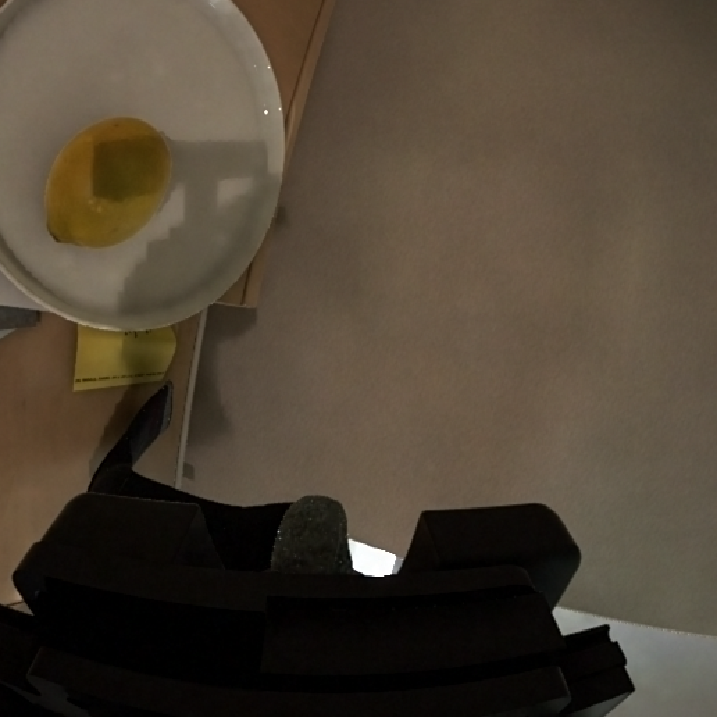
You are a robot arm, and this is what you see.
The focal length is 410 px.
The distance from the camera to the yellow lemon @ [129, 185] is 157 mm.
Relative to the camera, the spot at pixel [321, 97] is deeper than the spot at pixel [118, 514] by 429 mm.
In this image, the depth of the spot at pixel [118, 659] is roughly 29 mm.
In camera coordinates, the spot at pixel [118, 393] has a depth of 283 mm.
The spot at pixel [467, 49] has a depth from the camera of 393 mm.
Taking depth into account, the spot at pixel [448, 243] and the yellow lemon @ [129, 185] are 311 mm apart.
